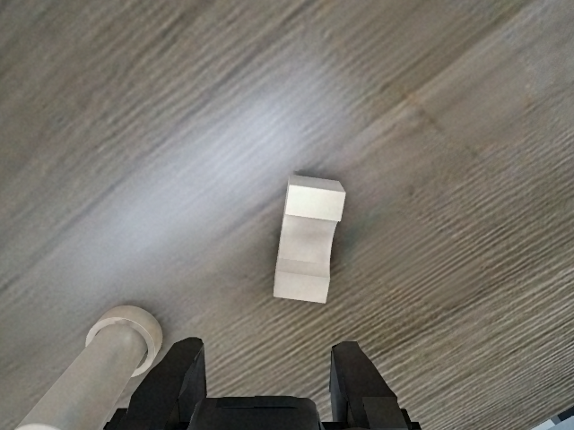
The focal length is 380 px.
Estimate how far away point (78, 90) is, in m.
0.20
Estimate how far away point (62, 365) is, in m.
0.25
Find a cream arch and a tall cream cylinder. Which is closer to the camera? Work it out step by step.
Cream arch: at (322, 207), depth: about 18.9 cm
Tall cream cylinder: at (84, 408), depth: about 16.5 cm
Comparison: 16.5 < 18.9
Closer: tall cream cylinder
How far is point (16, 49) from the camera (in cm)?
19.8
